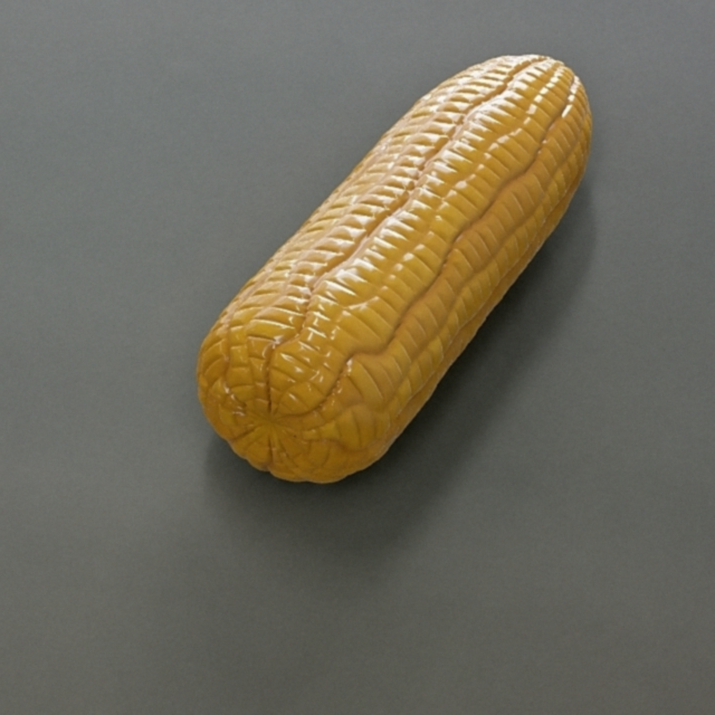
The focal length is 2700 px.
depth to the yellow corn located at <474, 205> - 58.1 cm
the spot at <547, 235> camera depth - 60.6 cm
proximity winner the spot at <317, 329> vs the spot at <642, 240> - The spot at <317, 329>
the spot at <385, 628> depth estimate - 54.8 cm
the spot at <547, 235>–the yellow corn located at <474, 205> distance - 3.1 cm
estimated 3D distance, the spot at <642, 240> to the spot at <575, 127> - 3.9 cm
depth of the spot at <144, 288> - 60.4 cm
